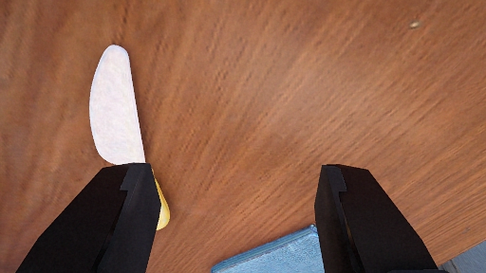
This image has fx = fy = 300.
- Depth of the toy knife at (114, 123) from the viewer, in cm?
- 15.5cm.
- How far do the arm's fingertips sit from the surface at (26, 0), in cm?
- 11.5cm.
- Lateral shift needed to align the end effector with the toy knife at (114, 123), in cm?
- 6.5cm left.
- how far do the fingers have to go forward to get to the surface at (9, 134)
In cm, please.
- 6.6cm.
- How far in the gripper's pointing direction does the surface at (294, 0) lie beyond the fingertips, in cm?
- 6.5cm.
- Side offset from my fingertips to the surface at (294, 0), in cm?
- 2.3cm right.
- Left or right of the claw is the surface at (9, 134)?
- Left.
